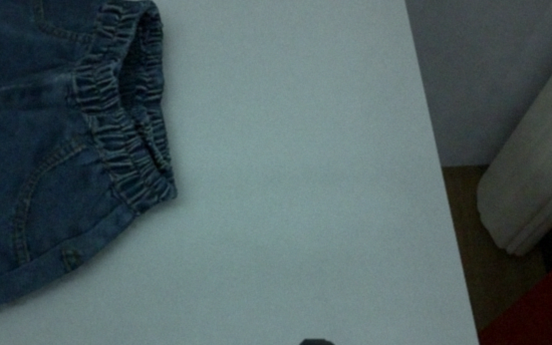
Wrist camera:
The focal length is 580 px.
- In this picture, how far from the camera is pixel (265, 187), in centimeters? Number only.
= 48.6
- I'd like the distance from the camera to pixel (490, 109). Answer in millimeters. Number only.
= 1189
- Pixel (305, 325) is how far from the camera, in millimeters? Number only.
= 422
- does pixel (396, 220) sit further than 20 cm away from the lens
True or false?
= True.
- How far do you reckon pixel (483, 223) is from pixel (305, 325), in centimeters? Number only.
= 96.8
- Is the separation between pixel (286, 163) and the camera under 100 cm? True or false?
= True.
